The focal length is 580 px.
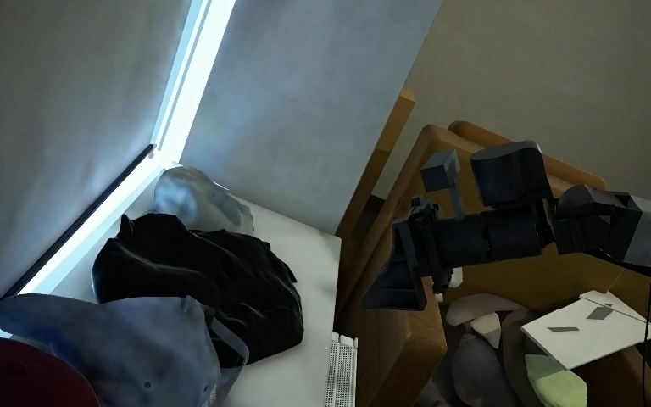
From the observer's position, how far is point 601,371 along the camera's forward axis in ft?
5.124

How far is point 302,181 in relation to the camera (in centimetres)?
119.0

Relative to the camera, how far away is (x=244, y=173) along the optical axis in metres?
1.193

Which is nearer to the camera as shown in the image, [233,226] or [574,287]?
[233,226]

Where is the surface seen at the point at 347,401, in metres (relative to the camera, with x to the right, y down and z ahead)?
(0.041, 0.361, 1.060)

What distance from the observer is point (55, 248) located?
0.776 metres

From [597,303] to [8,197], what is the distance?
158.0 cm

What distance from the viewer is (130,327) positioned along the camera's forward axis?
58.2 cm

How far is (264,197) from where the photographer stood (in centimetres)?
121.1

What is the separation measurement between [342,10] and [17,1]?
0.688 metres

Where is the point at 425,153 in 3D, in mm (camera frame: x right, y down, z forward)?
(285, -141, 1652)

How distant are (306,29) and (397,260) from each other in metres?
0.591

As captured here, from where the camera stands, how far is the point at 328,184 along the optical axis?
1188 mm

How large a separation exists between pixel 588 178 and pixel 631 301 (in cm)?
42.4

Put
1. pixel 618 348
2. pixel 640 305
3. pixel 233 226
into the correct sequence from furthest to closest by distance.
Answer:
1. pixel 640 305
2. pixel 618 348
3. pixel 233 226

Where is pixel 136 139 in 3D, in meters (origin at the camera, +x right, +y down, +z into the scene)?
(-0.335, -0.114, 1.035)

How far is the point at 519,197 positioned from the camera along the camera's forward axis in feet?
1.937

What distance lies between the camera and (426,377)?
1.239 m

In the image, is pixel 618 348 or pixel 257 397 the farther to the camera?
pixel 618 348

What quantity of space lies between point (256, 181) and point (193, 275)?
0.406 meters

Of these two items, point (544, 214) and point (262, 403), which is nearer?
point (544, 214)

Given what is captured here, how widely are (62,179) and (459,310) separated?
1.168m

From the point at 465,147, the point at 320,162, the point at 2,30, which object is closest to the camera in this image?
the point at 2,30
